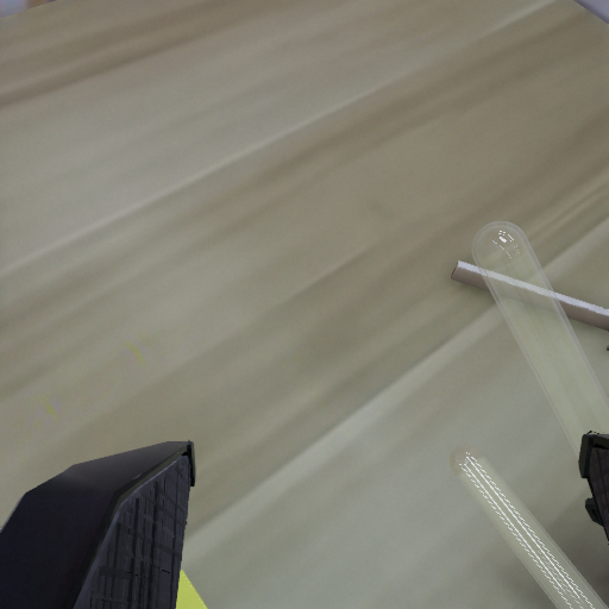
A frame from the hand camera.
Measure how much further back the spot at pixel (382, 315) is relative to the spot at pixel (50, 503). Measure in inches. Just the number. 11
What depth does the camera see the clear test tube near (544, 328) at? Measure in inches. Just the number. 7
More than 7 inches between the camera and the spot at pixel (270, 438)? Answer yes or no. yes
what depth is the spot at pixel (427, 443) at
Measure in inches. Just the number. 11
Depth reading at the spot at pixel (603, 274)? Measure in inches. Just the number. 14
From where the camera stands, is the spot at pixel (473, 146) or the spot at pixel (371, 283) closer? spot at pixel (371, 283)
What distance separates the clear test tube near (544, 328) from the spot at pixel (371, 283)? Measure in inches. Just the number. 6
